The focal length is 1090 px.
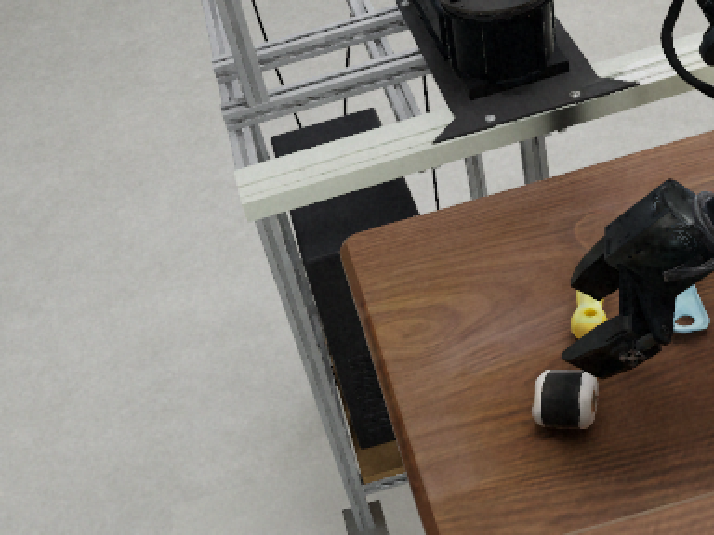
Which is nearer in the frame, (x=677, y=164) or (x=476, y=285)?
(x=476, y=285)

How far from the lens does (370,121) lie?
4.163 ft

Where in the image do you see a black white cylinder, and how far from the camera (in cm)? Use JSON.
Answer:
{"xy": [573, 398], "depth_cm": 65.3}

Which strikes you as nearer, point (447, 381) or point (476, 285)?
point (447, 381)

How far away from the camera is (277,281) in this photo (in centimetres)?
106.0

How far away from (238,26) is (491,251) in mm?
305

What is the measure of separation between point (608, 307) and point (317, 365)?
45.3 centimetres

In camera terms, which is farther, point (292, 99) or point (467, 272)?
point (292, 99)

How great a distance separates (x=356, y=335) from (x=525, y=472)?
20.89 inches

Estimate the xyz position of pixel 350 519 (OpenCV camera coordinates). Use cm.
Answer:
(-0.8, 30.9, 134.0)

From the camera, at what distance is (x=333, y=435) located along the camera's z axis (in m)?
1.218

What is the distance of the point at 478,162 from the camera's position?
1.403m

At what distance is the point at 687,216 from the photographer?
1.845 feet

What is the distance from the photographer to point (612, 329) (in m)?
0.590

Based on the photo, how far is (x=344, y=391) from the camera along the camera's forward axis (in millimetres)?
1224

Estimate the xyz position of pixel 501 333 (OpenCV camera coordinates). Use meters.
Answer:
(0.098, 0.045, 0.747)

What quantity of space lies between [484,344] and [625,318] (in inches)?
6.59

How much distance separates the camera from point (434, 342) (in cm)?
75.3
